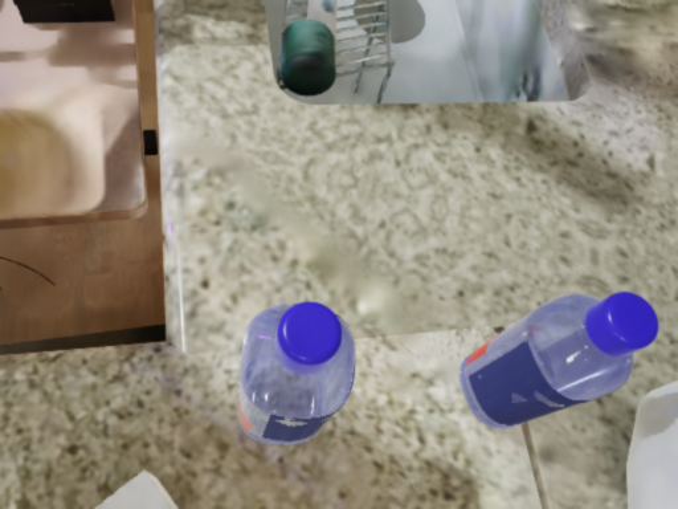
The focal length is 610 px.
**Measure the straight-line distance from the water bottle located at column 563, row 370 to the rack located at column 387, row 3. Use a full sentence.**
The segment joining the water bottle located at column 563, row 370 and the rack located at column 387, row 3 has a length of 47.3 cm.

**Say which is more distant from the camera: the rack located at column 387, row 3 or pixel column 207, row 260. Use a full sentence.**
Comparing the rack located at column 387, row 3 with pixel column 207, row 260, the object at greater depth is the rack located at column 387, row 3.

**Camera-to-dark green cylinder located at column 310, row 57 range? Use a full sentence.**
The picture puts the dark green cylinder located at column 310, row 57 at a depth of 54.5 cm.

